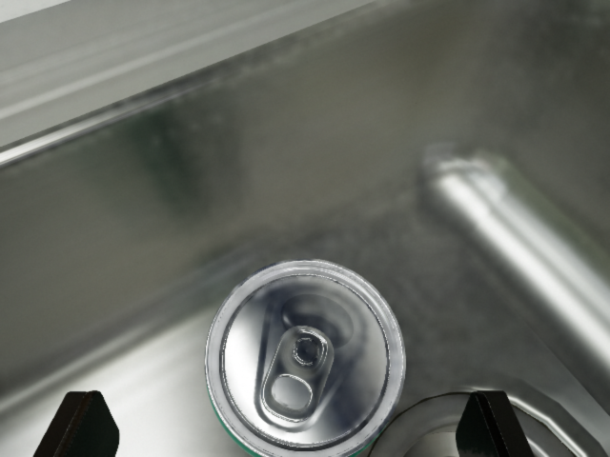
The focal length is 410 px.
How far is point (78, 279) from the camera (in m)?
0.168
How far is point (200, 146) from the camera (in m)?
0.152
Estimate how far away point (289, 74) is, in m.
0.150
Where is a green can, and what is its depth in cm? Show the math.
Position in the image: (321, 377)
Edges: (203, 357), (405, 357)
Size in pixels = 405 - 203 = 202 px
Actual size ≈ 5.4 cm
Depth = focal length * actual size / size in pixels = 410 * 5.4 / 202 = 11.0 cm
